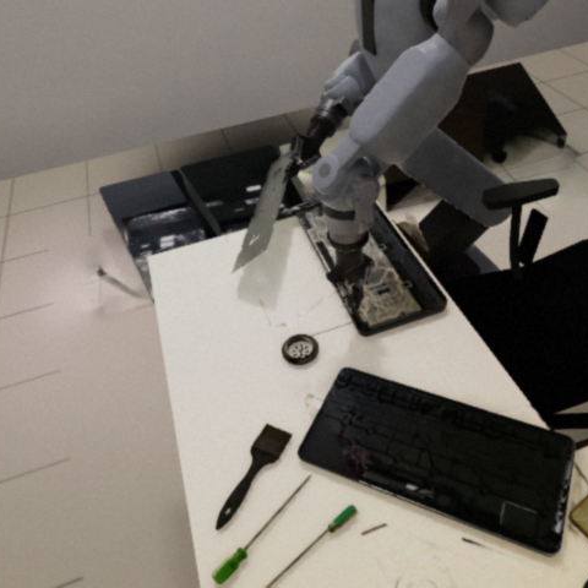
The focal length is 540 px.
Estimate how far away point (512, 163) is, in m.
2.710
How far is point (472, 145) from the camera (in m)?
2.710
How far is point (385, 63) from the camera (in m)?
1.212
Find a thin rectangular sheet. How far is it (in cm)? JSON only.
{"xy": [271, 201], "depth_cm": 128.1}
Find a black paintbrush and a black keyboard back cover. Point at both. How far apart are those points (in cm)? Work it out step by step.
Black paintbrush: at (268, 445), depth ≈ 90.6 cm
Black keyboard back cover: at (500, 467), depth ≈ 85.3 cm
Gap across the image ≈ 37.3 cm
Depth gap = 90.6 - 85.3 = 5.3 cm
Straight-line distance = √(gap across the image² + depth gap²) = √(37.3² + 5.3²) = 37.7 cm
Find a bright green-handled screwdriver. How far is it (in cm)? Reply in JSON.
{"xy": [227, 567], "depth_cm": 76.5}
